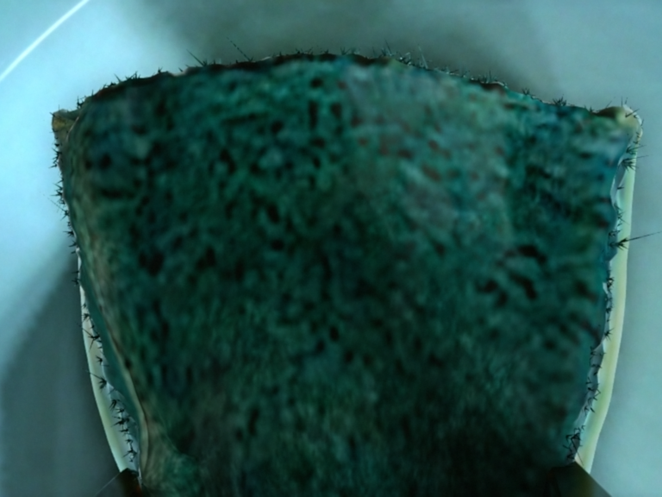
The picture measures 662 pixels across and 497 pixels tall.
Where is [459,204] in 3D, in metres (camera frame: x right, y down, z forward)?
(0.010, -0.004, 0.086)

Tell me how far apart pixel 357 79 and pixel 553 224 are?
2.0cm

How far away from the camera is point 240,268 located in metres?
0.084

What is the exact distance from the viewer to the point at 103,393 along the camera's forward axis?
9.4cm

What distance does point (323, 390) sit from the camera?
81 millimetres

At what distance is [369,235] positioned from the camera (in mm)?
83

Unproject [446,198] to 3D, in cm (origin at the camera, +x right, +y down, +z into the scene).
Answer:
(0.9, -0.4, 8.6)

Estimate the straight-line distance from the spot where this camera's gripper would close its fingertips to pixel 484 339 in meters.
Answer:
0.023

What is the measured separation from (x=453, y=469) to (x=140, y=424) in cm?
2.6

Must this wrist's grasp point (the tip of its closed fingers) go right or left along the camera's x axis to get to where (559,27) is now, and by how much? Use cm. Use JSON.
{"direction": "right", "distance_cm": 2.5}

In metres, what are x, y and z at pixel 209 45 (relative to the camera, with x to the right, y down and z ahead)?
(-0.014, -0.024, 0.124)

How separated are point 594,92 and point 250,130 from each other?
5.0cm

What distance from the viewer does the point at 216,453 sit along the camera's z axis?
0.085 meters

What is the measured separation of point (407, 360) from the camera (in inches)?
3.27

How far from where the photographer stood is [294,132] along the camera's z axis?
85 millimetres

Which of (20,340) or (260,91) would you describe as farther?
(20,340)

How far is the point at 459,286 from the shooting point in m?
0.085

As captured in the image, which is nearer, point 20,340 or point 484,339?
point 484,339

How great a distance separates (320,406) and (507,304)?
18mm

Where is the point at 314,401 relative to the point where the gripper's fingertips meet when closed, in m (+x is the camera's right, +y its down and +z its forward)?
(-0.003, -0.014, -0.016)

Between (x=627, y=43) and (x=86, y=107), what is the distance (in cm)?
6.3

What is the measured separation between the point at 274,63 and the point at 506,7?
45mm

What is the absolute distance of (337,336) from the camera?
81mm

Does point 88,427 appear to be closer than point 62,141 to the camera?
No
